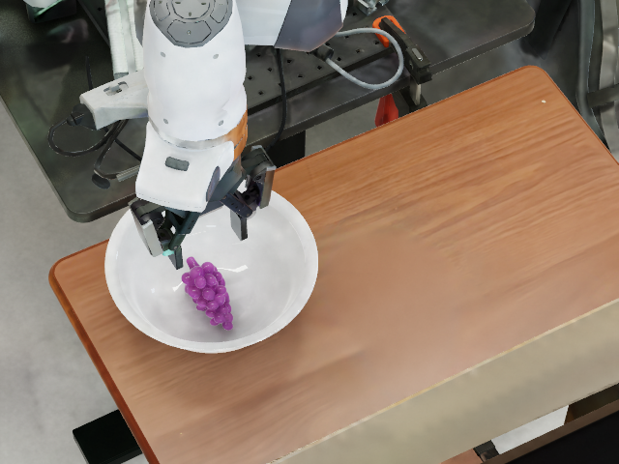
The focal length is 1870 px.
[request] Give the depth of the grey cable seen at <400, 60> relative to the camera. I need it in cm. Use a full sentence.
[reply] The estimated depth of the grey cable seen at <400, 60> from the camera is 209 cm.
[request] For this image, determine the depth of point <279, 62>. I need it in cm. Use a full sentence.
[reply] The camera sees point <279, 62> at a depth of 211 cm.
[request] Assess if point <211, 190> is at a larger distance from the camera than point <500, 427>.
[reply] no
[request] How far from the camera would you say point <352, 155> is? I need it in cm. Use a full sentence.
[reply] The distance between the lens and point <352, 155> is 200 cm.
